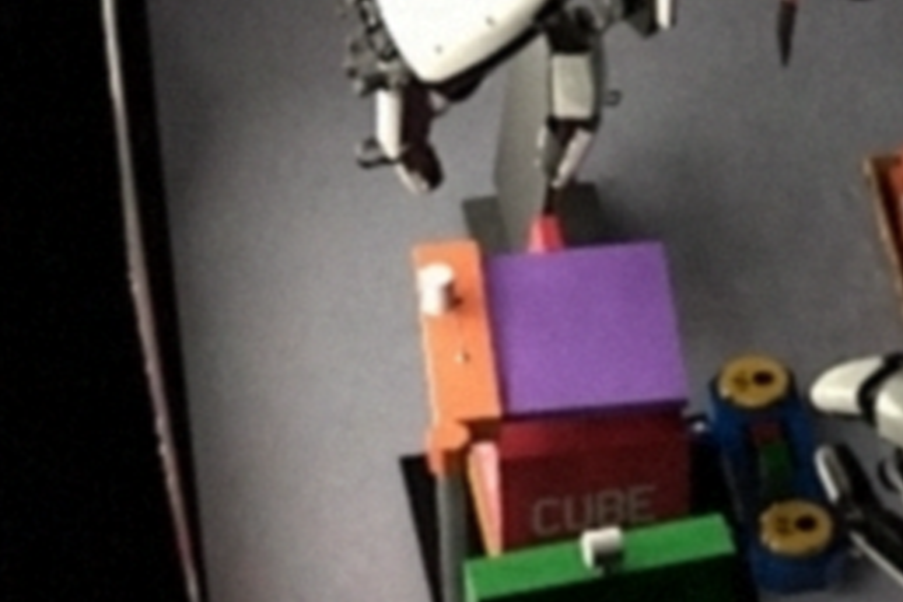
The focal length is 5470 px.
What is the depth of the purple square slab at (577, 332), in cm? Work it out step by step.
Actual size ≈ 9.7 cm
Edges: (490, 340), (674, 325)
Size in pixels = √((674 - 490)² + (340 - 325)²) = 185 px
Distance from the camera = focal length · actual size / size in pixels = 5470 · 9.7 / 185 = 286.8 cm
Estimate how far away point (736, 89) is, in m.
3.21
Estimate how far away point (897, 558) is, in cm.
275.1
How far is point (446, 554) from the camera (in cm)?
285.1
